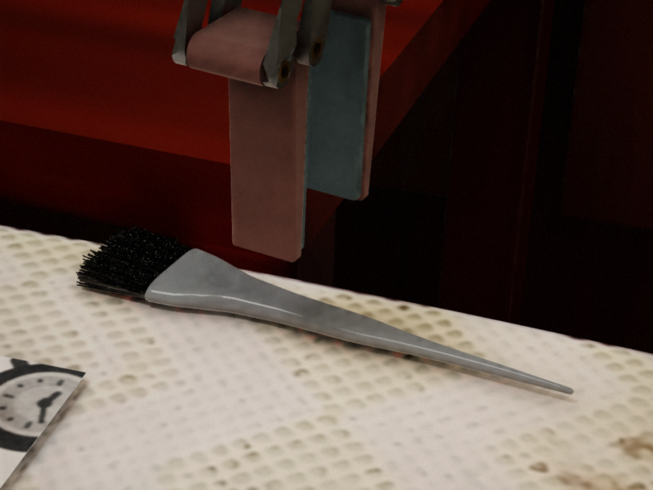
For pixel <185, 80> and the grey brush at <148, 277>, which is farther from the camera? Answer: pixel <185, 80>
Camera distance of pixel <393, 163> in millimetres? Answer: 1263 millimeters
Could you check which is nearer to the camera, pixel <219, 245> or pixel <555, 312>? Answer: pixel <219, 245>
